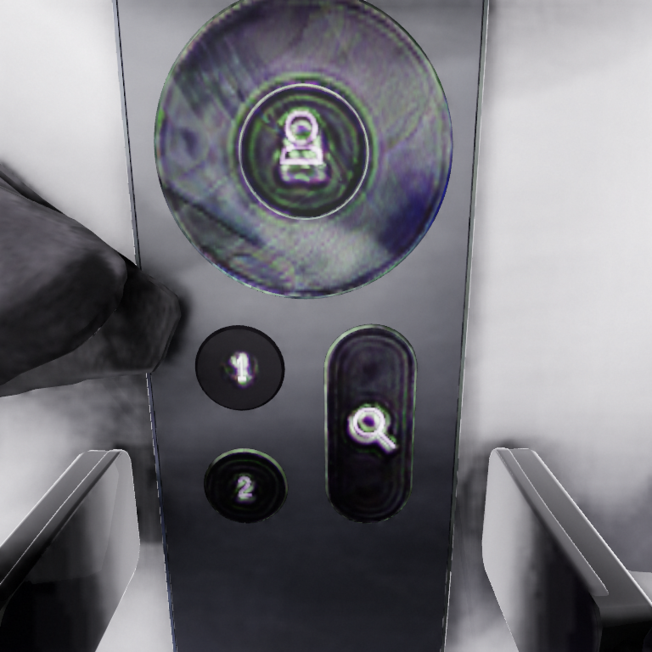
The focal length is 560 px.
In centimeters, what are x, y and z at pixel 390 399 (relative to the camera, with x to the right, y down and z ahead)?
(0.9, 1.1, 8.0)

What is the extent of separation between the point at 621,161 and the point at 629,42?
0.052 ft

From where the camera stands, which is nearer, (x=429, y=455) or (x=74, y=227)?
(x=74, y=227)

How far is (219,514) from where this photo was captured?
86mm

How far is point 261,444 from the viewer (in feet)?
0.271

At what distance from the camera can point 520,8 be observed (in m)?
0.076

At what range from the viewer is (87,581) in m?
0.074

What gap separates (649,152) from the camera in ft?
0.267

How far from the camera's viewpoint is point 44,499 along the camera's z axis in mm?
73

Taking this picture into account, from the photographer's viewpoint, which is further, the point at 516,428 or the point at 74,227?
the point at 516,428

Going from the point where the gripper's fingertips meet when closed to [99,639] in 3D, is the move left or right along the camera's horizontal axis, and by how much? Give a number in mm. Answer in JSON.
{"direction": "left", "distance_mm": 29}

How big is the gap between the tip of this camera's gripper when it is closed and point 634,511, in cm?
5.7

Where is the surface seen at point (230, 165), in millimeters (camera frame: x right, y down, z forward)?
(-12, -21, 72)

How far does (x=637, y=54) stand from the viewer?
78 millimetres

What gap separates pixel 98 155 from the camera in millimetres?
81

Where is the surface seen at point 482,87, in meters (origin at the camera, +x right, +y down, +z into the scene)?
(0.020, -0.030, 0.070)

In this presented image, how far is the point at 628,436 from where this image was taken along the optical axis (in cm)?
9.3

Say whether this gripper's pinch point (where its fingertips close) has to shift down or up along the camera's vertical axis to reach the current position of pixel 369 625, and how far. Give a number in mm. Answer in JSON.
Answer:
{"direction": "down", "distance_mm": 22}

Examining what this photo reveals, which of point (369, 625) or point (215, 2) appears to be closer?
point (215, 2)

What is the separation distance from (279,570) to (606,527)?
57mm

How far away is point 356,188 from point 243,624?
71 mm

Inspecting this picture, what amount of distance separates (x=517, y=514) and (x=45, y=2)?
95 millimetres

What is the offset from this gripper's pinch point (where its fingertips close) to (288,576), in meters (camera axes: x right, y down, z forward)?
(-0.003, 0.012, -0.008)

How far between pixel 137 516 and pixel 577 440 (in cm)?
7.5
